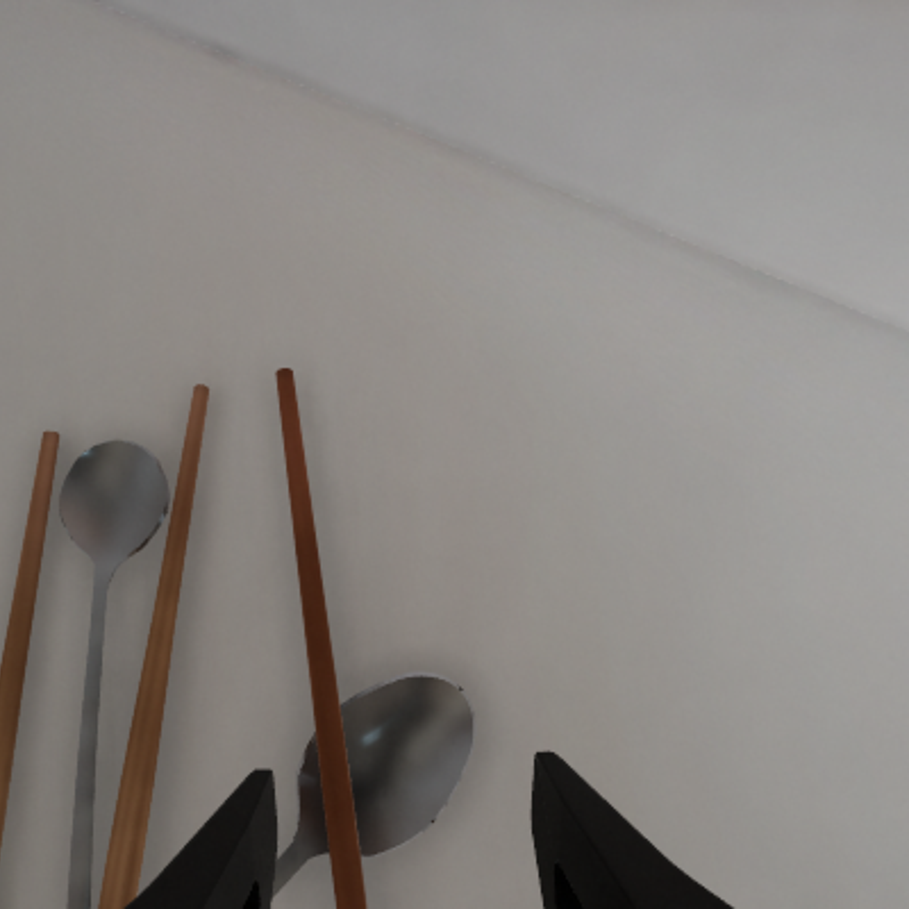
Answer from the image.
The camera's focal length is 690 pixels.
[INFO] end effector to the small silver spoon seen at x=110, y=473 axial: 11 centimetres
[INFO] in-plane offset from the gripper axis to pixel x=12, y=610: left 11 centimetres; down 2 centimetres
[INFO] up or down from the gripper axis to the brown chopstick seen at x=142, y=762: down
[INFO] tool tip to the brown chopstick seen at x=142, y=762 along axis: 6 centimetres
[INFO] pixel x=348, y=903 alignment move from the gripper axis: left 1 centimetre; down 8 centimetres
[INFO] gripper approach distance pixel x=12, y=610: 9 centimetres
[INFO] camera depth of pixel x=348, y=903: 17 centimetres
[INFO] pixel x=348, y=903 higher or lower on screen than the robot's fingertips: lower
